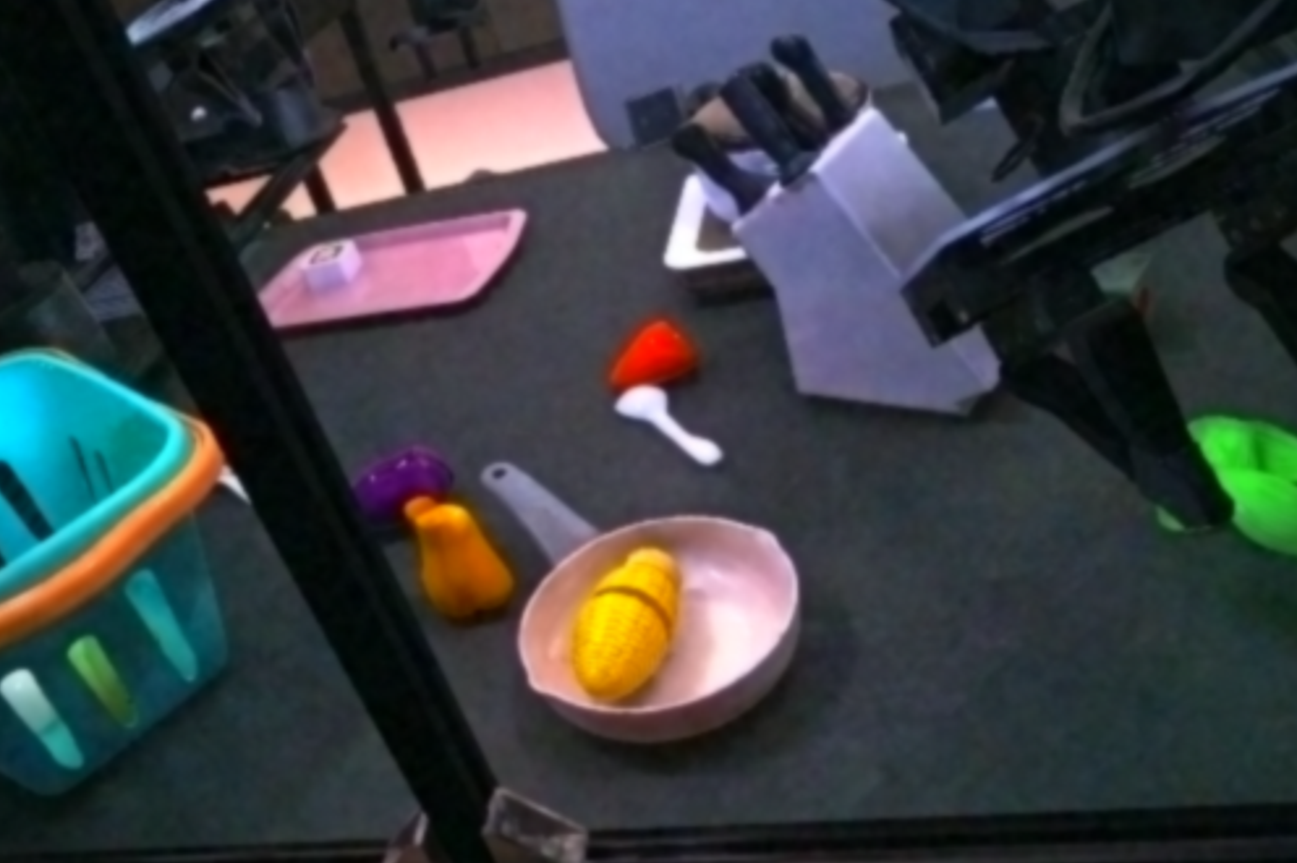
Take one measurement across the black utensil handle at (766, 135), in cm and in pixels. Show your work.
Physical size: about 5.5 cm
Edges: (721, 87), (802, 173)
Size in the image = sqrt((802 - 721)^2 + (173 - 87)^2) = 118 px
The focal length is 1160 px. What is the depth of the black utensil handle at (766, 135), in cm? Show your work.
Depth = focal length * physical size / size in the image = 1160 * 5.5 / 118 = 54.1 cm
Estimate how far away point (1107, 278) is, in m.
0.566
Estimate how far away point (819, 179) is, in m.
0.539
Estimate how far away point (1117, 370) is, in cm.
35.1
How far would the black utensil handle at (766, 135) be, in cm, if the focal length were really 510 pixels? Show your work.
Depth = focal length * physical size / size in the image = 510 * 5.5 / 118 = 23.8 cm
